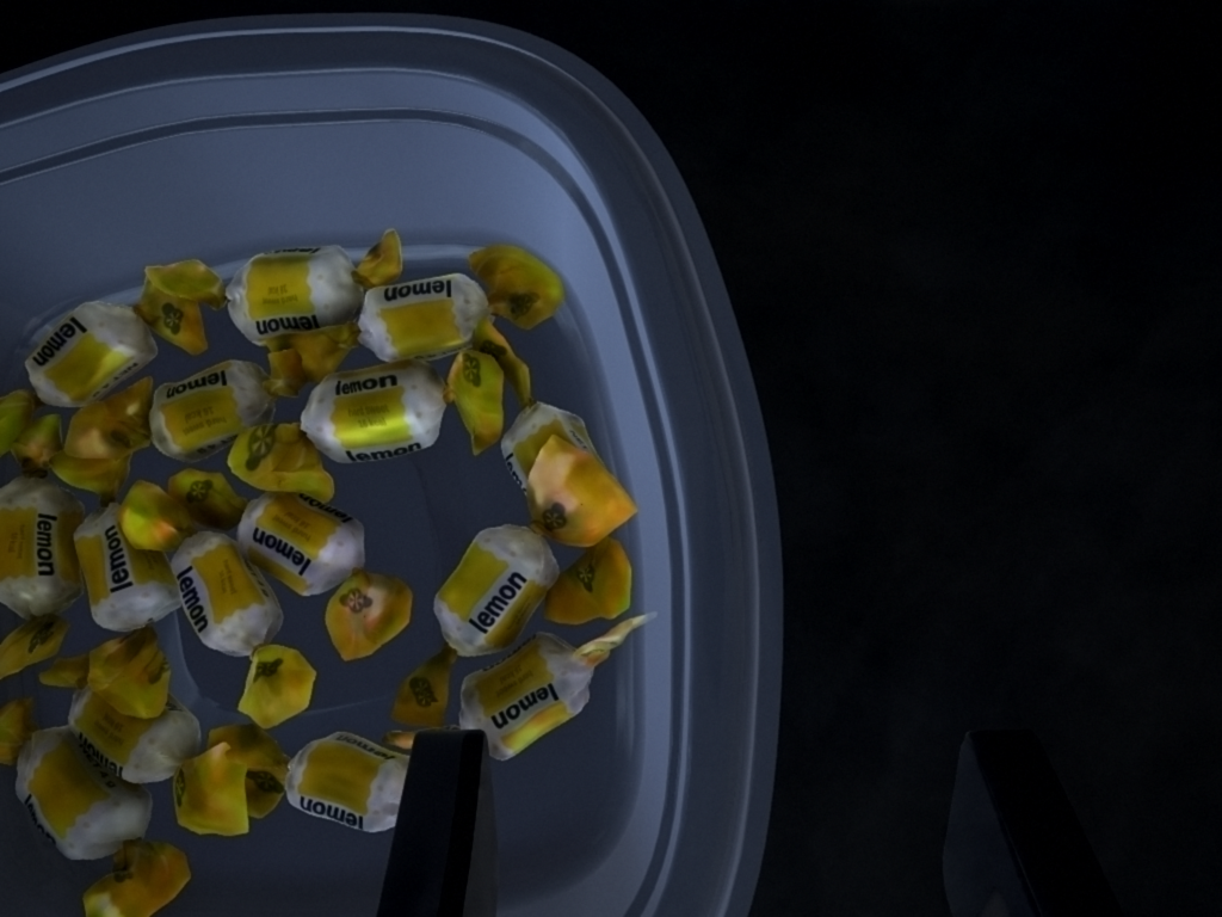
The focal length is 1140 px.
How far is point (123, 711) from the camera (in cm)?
21.0
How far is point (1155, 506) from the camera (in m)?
0.207
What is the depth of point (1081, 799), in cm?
20.1
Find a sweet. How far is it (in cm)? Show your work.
Pixel: (253, 617)
Edges: (187, 616), (258, 570)
Apparent size = √((258 - 187)² + (616 - 570)²) = 85 px
Real size ≈ 1.6 cm
Distance from the camera = focal length · real size / apparent size = 1140 · 1.6 / 85 = 21.5 cm
